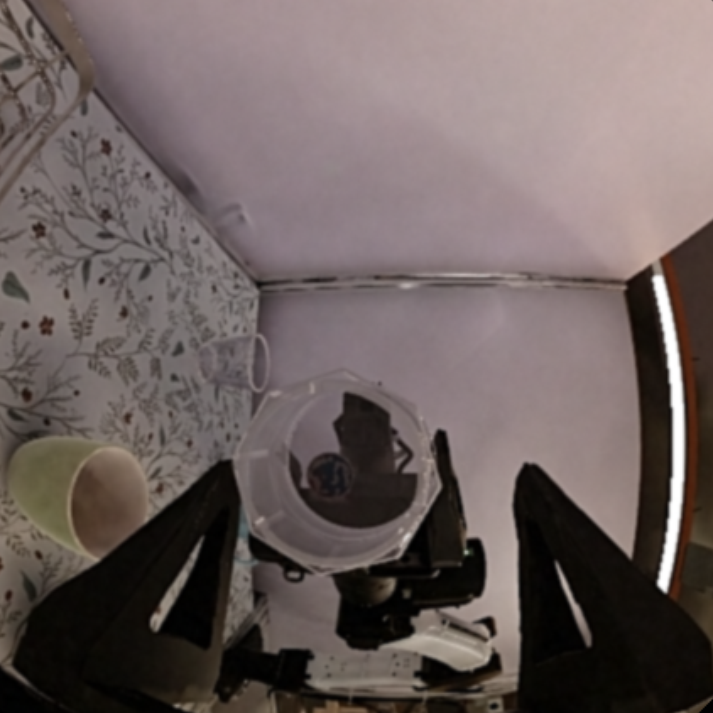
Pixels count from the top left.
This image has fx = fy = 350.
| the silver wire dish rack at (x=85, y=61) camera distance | 103 millimeters |
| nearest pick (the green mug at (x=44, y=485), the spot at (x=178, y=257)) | the green mug at (x=44, y=485) |
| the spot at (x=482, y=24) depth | 192 millimeters |
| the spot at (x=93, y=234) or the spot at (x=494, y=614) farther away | the spot at (x=494, y=614) |
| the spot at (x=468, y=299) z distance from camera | 755 millimeters |
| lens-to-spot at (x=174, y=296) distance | 412 millimeters |
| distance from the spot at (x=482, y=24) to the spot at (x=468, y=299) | 604 millimeters |
